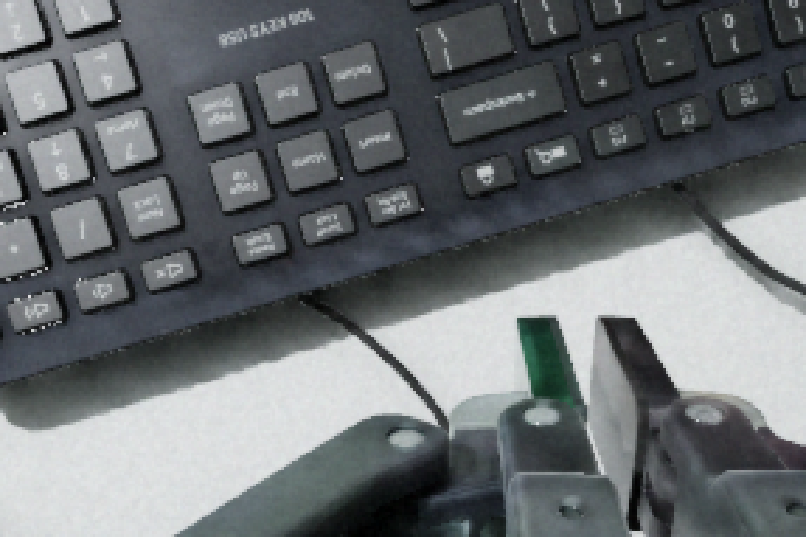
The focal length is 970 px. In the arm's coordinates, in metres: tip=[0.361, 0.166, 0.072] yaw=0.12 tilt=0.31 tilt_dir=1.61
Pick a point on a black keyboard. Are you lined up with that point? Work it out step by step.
Black keyboard: at (593, 32)
Where the gripper would land: (494, 319)
Error right in the picture ≈ 0.026 m
Error up in the picture ≈ 0.080 m
Picture right, in the arm's axes = (cos(yaw), sin(yaw)) = (cos(0.12), sin(0.12)) = (0.993, 0.120)
Picture up, in the arm's axes = (-sin(yaw), cos(yaw)) = (-0.120, 0.993)
Move = error right × picture right + error up × picture up = 0.026 × (0.993, 0.120) + 0.080 × (-0.120, 0.993) = (0.016, 0.083) m
Goal = tip + move = (0.361, 0.166) + (0.016, 0.083) = (0.377, 0.249) m
Distance to move = √(0.016² + 0.083²) = 0.085 m
Lined up (within 0.02 m)? 0.085 ≥ 0.02, so no
